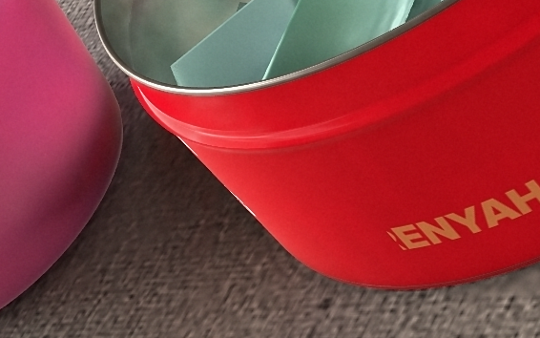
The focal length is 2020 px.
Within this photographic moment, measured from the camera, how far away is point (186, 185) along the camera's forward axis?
0.76 metres

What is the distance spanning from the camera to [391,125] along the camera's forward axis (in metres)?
0.57

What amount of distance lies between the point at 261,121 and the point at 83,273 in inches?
7.57

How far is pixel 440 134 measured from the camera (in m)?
0.57

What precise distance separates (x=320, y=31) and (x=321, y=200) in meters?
0.05

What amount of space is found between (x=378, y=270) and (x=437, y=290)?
0.066 ft

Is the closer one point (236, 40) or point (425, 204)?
point (425, 204)

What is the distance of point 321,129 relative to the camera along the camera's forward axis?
57.8 centimetres

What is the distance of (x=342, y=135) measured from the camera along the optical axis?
22.61 inches

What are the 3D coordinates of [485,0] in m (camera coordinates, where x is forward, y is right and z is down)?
(0.541, 0.058, -0.045)

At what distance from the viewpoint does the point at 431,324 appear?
0.61 meters

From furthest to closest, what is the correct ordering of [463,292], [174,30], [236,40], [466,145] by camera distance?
1. [174,30]
2. [236,40]
3. [463,292]
4. [466,145]

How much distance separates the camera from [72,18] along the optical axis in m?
0.92

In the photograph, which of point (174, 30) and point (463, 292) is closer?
point (463, 292)

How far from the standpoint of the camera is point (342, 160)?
23.05 inches

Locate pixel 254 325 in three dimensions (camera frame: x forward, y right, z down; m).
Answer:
(0.669, -0.005, 0.052)

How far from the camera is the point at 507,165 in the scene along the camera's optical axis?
22.57 inches

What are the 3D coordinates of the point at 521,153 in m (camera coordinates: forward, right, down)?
(0.570, 0.071, -0.004)

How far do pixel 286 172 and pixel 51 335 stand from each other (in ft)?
0.58

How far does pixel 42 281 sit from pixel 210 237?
88 mm

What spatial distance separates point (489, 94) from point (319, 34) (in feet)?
0.23

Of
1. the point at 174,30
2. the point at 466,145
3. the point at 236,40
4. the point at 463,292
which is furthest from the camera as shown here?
the point at 174,30

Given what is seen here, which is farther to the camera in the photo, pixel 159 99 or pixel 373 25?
pixel 159 99
